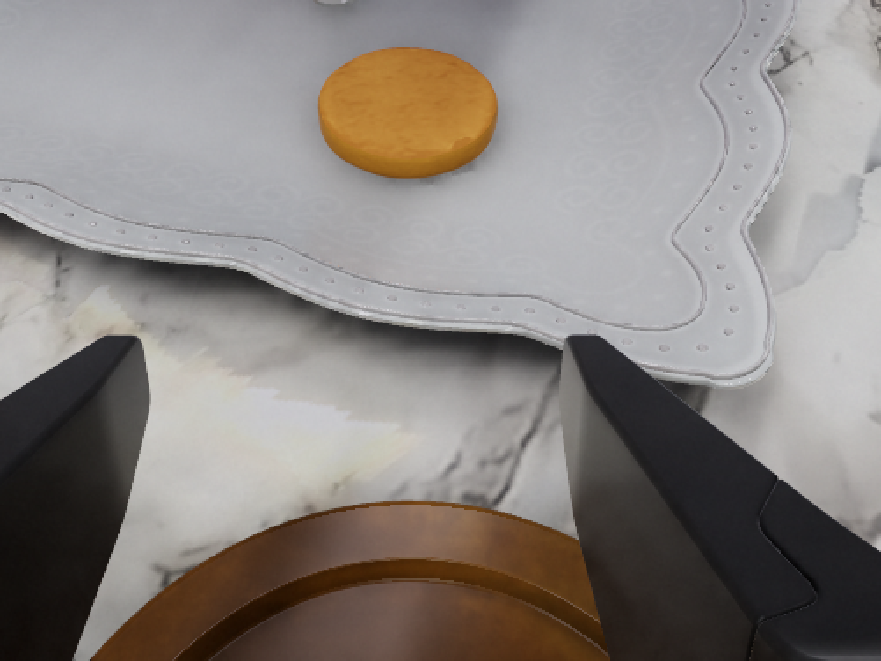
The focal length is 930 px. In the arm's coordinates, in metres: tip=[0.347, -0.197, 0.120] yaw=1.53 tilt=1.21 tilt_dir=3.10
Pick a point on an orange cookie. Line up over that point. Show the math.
Orange cookie: pixel (429, 115)
Spot straight below the gripper: (367, 538)
Error right in the image ≈ 0.011 m
Error up in the image ≈ 0.104 m
Image right, in the arm's axes = (cos(yaw), sin(yaw)) = (cos(1.53), sin(1.53)) = (0.041, 0.999)
Image up, in the arm's axes = (-sin(yaw), cos(yaw)) = (-0.999, 0.041)
Move = error right × image right + error up × image up = 0.011 × (0.041, 0.999) + 0.104 × (-0.999, 0.041) = (-0.103, 0.015) m
Goal = tip + move = (0.347, -0.197) + (-0.103, 0.015) = (0.244, -0.182) m
Length of the move = √((-0.103)² + 0.015²) = 0.104 m
Lined up to begin with (within 0.02 m)? 0.104 ≥ 0.02, so no
